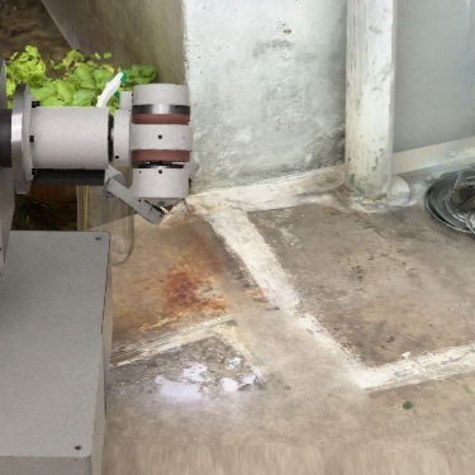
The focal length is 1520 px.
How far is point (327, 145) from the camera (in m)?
3.455
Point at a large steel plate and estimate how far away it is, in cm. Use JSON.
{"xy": [435, 190], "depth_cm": 347.8}
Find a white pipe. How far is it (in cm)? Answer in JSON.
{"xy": [366, 161], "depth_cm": 335.9}
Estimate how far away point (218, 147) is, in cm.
334.2
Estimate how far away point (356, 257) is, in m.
3.261
